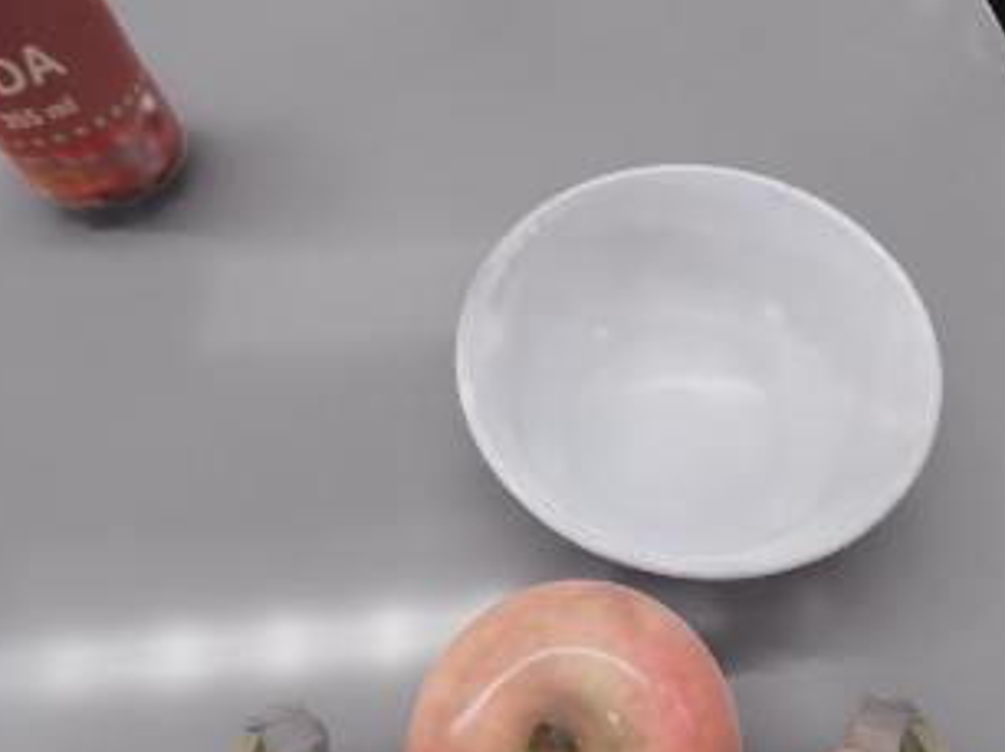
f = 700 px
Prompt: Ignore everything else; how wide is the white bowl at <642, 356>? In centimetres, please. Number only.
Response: 13

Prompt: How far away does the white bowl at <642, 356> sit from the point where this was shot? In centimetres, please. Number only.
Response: 25

